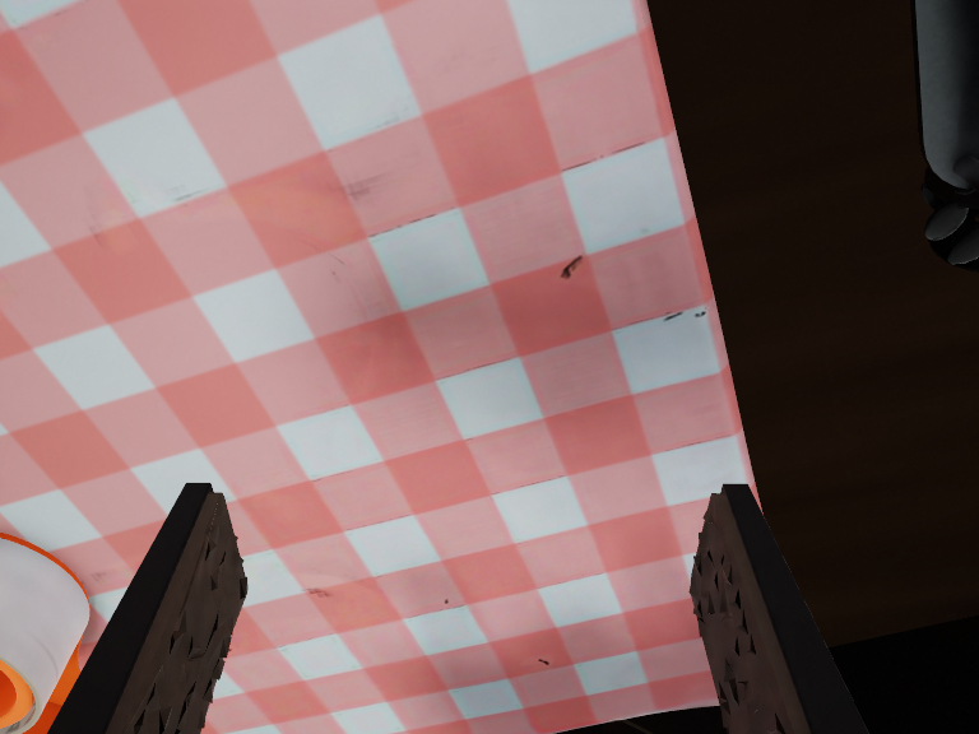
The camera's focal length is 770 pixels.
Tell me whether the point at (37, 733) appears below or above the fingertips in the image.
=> In the image, the point at (37, 733) is below the fingertips.
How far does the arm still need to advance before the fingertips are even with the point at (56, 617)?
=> That'd be 11.0 centimeters.
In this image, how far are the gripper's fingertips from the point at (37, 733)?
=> The fingertips are 35.6 centimeters from the point at (37, 733).
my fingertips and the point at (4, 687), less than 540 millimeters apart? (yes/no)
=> Yes.
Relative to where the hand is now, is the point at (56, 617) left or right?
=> left
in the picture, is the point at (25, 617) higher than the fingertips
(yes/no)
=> No.
